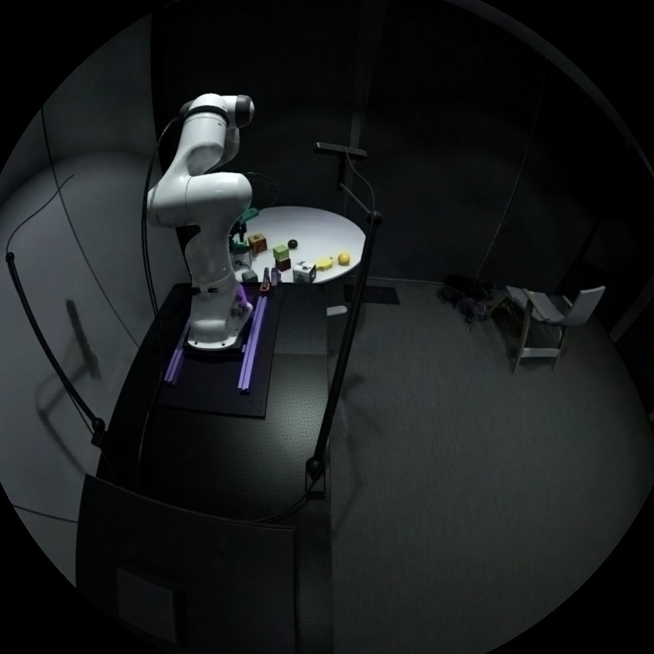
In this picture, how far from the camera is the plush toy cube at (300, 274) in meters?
Approx. 1.03 meters.

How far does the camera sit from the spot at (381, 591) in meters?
Approx. 0.73 meters.

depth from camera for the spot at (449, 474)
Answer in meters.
Approx. 1.20 meters.

